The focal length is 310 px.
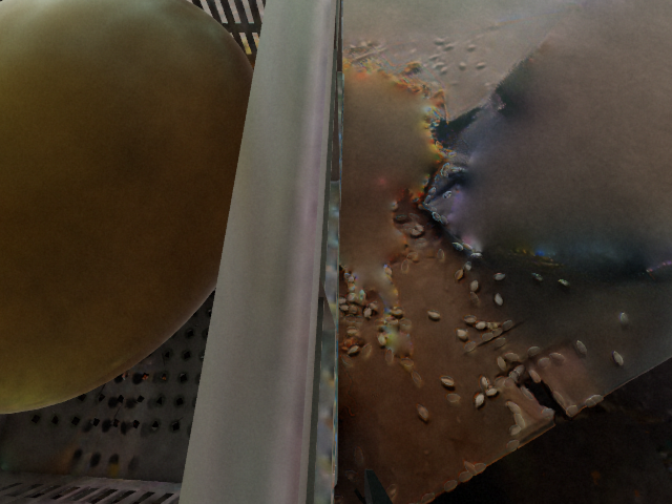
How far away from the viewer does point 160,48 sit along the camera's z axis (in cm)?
18.8

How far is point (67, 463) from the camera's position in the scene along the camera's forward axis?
0.27m

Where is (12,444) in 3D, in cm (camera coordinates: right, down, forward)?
(-30.8, 18.3, 28.1)

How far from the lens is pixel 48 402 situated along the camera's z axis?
7.10 inches

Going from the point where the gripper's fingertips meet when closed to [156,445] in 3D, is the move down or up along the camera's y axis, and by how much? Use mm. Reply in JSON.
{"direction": "down", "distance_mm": 127}

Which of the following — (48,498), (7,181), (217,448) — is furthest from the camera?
(48,498)

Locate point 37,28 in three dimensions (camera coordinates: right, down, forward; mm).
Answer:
(-160, -119, 158)

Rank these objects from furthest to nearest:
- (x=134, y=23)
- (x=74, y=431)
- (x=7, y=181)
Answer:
(x=74, y=431)
(x=134, y=23)
(x=7, y=181)

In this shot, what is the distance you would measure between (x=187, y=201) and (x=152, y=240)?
0.03 metres

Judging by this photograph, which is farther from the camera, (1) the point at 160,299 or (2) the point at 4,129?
(1) the point at 160,299

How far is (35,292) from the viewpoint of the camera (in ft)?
0.47

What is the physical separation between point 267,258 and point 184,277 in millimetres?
185

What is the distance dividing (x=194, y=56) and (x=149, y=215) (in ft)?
0.38

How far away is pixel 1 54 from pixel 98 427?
305 millimetres

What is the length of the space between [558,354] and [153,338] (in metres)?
0.36

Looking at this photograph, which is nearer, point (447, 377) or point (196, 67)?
point (196, 67)

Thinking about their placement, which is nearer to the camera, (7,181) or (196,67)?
(7,181)

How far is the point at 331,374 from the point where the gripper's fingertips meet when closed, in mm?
72

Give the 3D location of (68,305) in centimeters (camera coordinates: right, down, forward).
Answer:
(-13.7, 2.7, 15.3)

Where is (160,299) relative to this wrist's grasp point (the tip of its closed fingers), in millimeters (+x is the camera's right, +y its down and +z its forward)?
(-107, -21, 119)

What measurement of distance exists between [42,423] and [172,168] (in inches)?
12.01

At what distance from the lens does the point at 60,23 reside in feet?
0.54

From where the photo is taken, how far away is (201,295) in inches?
9.03

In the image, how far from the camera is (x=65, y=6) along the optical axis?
171mm

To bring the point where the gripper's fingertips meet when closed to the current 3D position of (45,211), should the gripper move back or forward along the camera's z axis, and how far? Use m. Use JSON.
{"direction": "forward", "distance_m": 0.071}

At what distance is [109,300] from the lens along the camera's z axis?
0.541ft

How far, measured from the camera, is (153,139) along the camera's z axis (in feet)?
0.56
